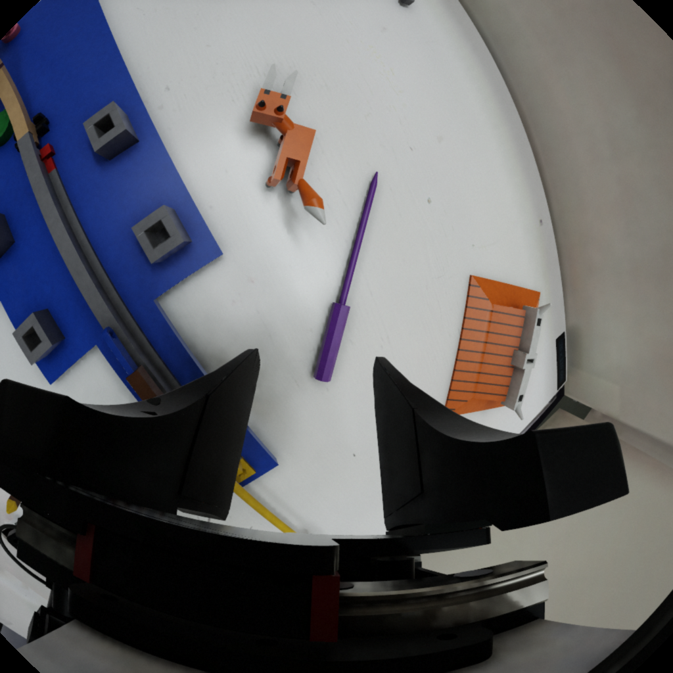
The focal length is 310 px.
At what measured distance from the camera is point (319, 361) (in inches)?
10.08

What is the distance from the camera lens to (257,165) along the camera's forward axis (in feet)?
0.689

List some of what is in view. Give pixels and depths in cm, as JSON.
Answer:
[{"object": "purple stick", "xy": [336, 321], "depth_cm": 25.0}, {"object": "rail", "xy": [81, 270], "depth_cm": 15.1}, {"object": "roof", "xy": [489, 304], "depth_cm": 31.1}, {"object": "fox", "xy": [275, 112], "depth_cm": 16.6}]

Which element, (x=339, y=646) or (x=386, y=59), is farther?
(x=386, y=59)

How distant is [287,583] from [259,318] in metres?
0.228

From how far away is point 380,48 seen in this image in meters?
0.212

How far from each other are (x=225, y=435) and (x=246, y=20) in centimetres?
32.6

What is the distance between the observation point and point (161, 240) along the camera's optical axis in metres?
0.187

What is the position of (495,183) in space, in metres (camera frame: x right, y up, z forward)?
(0.186, 0.179, 0.297)

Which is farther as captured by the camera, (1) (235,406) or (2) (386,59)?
(2) (386,59)

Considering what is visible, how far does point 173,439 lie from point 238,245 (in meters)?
0.185

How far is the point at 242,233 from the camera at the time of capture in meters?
0.220

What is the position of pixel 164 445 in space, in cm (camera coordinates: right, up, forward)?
(-4.0, -2.6, 6.1)

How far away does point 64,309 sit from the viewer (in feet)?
0.553

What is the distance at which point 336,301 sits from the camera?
0.859 feet

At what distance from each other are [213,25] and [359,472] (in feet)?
1.547

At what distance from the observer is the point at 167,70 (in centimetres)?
15.8

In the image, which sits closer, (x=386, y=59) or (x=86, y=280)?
(x=86, y=280)
